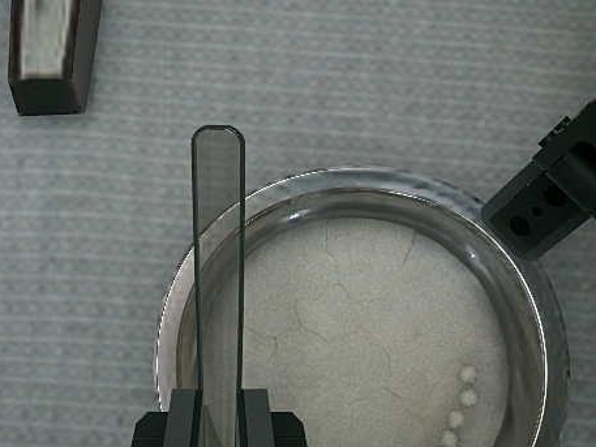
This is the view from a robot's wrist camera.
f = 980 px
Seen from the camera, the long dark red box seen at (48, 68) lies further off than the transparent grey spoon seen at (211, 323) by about 14.4 centimetres.
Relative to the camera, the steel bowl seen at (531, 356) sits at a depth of 33.7 centimetres.
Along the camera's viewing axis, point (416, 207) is 34.4 centimetres out.
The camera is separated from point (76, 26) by 35.0 centimetres.
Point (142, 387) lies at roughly 35.7 centimetres from the camera.
